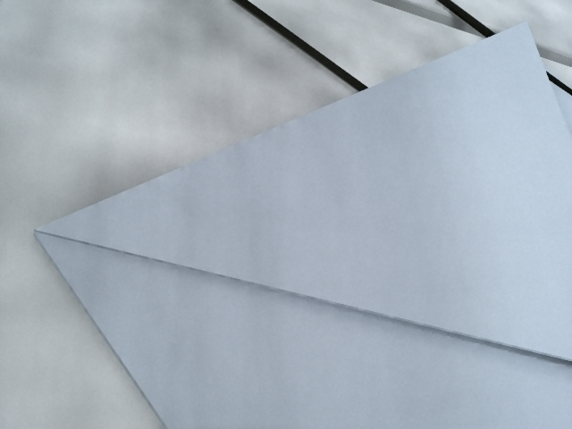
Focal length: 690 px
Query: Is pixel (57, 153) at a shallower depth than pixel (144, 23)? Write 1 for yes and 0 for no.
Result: 1
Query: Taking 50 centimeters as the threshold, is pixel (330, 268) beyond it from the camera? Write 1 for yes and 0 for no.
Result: 0
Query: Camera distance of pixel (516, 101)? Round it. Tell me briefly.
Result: 33 centimeters from the camera.
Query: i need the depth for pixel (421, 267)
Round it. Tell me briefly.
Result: It's about 24 centimeters away.
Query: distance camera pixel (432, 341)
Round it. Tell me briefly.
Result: It's about 23 centimeters away.
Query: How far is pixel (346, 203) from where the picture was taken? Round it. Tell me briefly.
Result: Around 25 centimeters.
